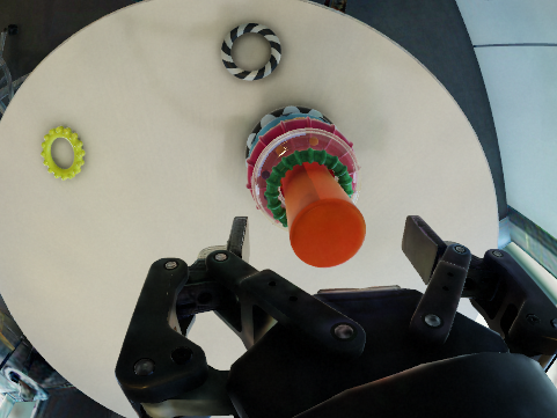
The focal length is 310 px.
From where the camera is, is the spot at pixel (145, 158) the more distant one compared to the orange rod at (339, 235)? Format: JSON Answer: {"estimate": true}
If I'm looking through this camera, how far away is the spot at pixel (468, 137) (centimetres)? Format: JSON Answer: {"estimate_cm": 32.8}
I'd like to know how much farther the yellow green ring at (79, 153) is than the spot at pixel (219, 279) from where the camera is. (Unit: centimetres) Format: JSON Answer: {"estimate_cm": 20.1}
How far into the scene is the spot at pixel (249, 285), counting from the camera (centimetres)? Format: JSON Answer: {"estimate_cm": 9.2}
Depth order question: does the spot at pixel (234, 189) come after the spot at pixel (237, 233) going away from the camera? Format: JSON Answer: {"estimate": true}
